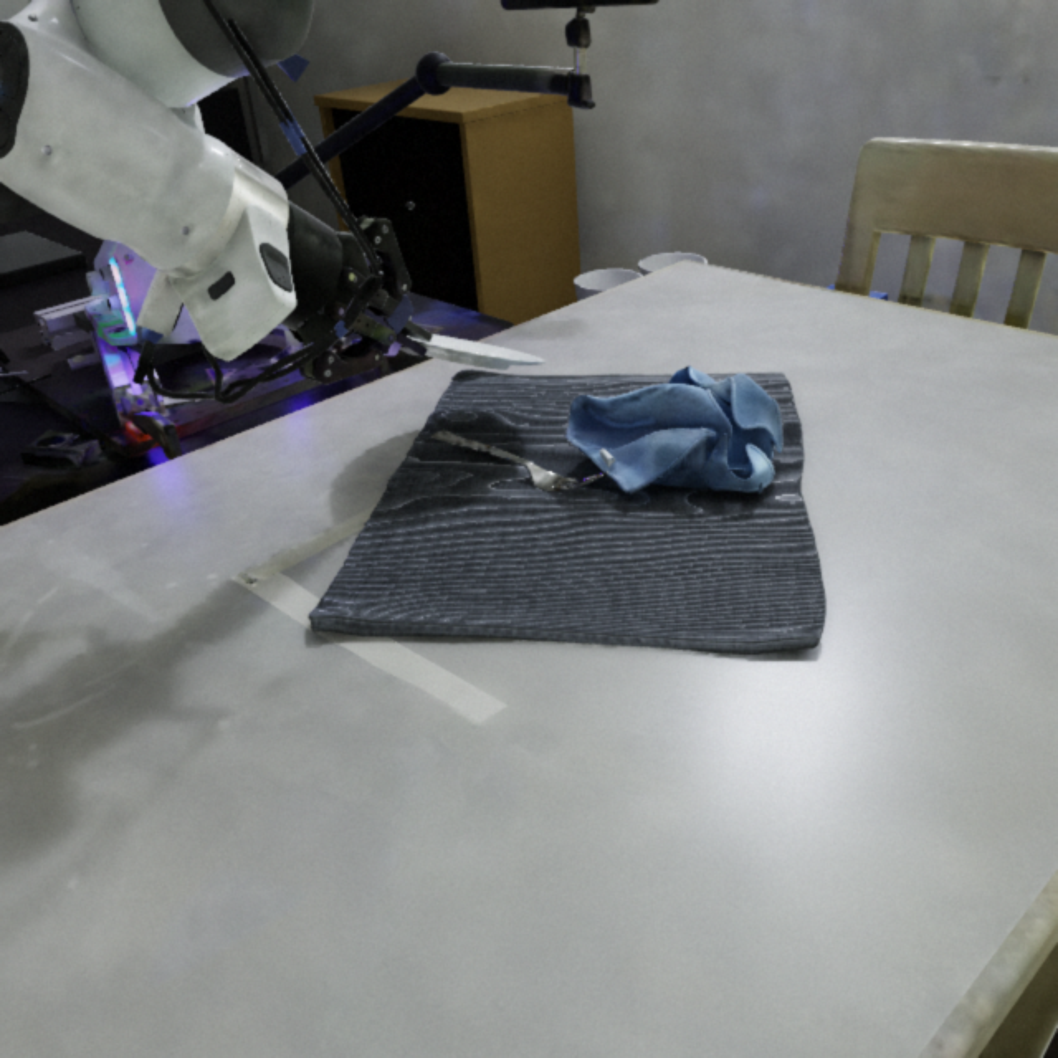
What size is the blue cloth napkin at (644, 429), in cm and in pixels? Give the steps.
Real span ~ 16.8 cm
Opposite edges: (567, 430), (781, 428)
Apparent span = sqrt((781 - 567)**2 + (430 - 428)**2) = 214 px
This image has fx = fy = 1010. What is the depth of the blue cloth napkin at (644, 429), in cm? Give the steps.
Depth = focal length * real span / apparent span = 1010 * 16.8 / 214 = 79.3 cm
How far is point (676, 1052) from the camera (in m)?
0.397
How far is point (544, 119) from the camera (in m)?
2.389
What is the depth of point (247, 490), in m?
0.832
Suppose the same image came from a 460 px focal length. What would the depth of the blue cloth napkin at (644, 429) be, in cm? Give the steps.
Depth = focal length * real span / apparent span = 460 * 16.8 / 214 = 36.1 cm
